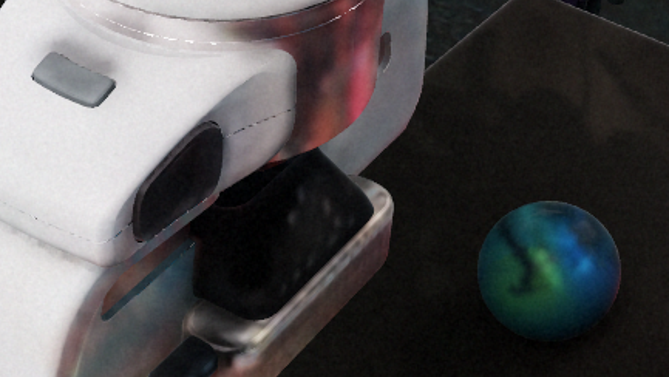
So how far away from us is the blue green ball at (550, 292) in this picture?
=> ~71.6 cm
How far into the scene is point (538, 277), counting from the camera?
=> ~71.6 cm
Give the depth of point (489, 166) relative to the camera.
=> ~85.3 cm
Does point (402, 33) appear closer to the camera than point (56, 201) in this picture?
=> no
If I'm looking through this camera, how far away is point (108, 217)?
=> ~37.2 cm
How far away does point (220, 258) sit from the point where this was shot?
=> ~44.5 cm
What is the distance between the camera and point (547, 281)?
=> ~71.5 cm
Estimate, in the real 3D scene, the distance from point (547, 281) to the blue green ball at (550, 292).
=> ~0.5 cm
